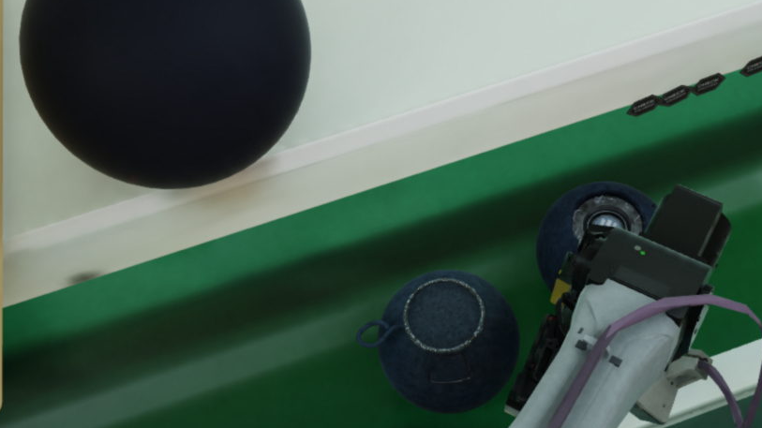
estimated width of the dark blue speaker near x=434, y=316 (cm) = 12.8
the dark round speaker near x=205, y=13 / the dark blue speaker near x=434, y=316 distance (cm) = 52.8
